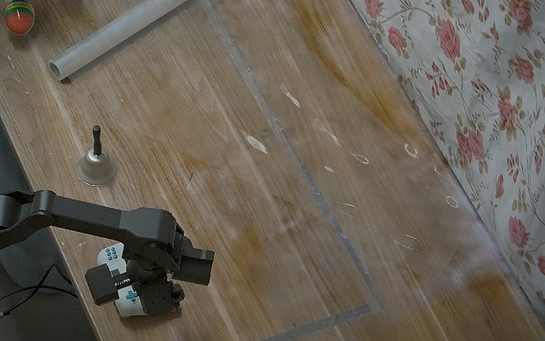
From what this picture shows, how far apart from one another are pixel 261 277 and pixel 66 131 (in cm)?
47.7

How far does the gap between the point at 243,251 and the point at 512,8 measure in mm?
656

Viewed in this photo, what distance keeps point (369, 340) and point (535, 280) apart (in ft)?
1.077

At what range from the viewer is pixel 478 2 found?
366.3 cm

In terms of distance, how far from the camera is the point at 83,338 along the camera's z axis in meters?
4.651

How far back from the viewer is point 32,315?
15.351 feet

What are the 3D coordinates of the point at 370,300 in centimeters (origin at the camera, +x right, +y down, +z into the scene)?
(17.3, 23.0, 371.7)

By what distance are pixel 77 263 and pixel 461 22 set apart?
0.810m

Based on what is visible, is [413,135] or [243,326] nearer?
[243,326]

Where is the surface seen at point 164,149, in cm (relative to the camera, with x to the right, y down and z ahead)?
(-20.0, -3.9, 388.7)

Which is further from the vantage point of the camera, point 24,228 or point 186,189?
point 186,189

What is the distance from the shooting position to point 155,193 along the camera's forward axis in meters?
3.827

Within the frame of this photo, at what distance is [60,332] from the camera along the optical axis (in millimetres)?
4657

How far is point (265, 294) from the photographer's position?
3711mm

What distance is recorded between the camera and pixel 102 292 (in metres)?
3.474

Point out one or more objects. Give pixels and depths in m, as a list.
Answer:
- bell (92, 163): 3.801 m
- colourful maraca (15, 9): 3.965 m
- long silver cylinder (59, 72): 3.970 m

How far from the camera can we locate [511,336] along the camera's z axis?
369.1cm
